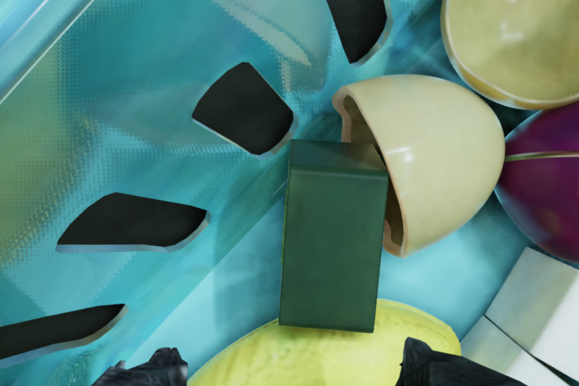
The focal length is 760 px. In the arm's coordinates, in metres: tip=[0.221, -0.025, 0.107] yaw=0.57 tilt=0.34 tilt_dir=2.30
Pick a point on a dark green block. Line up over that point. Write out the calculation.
Dark green block: pixel (335, 262)
Where the gripper would land: (290, 321)
Error right in the image ≈ 0.009 m
Error up in the image ≈ 0.013 m
Image right, in the arm's axes = (cos(yaw), sin(yaw)) = (cos(0.57), sin(0.57)) = (0.842, 0.540)
Image up, in the arm's axes = (-sin(yaw), cos(yaw)) = (-0.540, 0.842)
Move = error right · image right + error up · image up = 0.009 · (0.842, 0.540) + 0.013 · (-0.540, 0.842) = (0.001, 0.016) m
Target = tip + move = (0.221, -0.025) + (0.001, 0.016) = (0.222, -0.009) m
Distance to move = √(0.001² + 0.016²) = 0.016 m
Lined up to begin with (within 0.02 m)? 0.016 < 0.02, so yes
